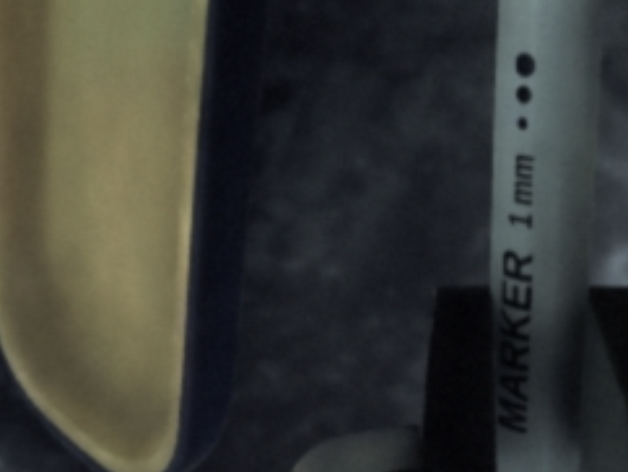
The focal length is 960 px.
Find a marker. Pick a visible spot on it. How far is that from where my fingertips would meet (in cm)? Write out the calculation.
Where the fingertips would meet: pixel (533, 356), depth: about 12.1 cm
Marker: pixel (546, 429), depth: about 11.6 cm
Ahead = object depth - fingertip depth = 11.6 - 12.1 = -0.5 cm
Right of the fingertips: about 0.1 cm
Down from the fingertips: about 0.8 cm
Total distance = sqrt(ahead^2 + right^2 + down^2) = sqrt((-0.5)^2 + 0.1^2 + 0.8^2) = 0.9 cm
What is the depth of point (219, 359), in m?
0.144
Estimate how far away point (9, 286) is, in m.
0.180
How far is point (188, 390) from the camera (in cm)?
14.1
